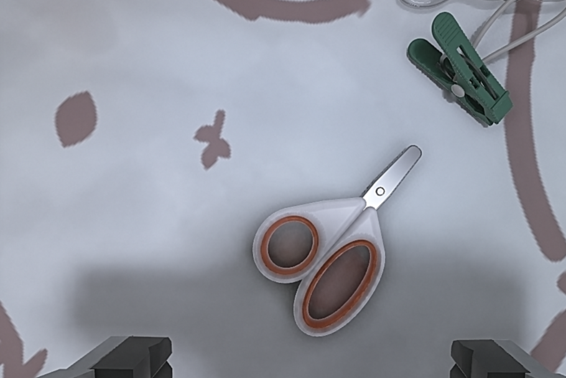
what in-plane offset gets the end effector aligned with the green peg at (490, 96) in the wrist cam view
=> 7.5cm right / 8.7cm up
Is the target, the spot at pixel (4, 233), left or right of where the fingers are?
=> Left
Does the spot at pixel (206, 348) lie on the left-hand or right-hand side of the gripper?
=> Left
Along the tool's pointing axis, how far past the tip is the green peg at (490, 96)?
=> 4.8cm
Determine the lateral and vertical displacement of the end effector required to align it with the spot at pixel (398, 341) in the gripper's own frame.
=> 3.9cm right / 2.2cm down
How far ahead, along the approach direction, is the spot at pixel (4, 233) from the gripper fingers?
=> 5.6cm
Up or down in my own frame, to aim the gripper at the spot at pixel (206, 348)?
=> Down
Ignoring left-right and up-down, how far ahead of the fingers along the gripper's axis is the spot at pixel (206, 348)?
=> 5.3cm
